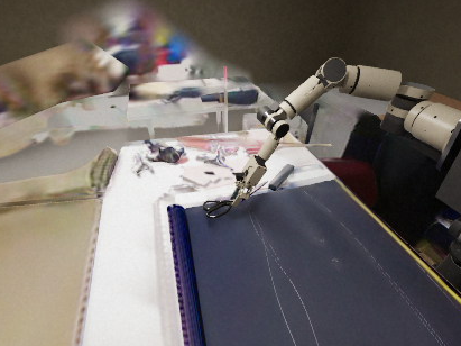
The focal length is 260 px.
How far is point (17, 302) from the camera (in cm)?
71.6
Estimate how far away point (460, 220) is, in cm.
78.1
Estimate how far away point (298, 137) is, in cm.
206.0
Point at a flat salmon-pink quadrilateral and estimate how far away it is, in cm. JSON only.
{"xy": [212, 146], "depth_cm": 140.8}
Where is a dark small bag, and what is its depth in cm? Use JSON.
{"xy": [164, 156], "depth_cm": 130.1}
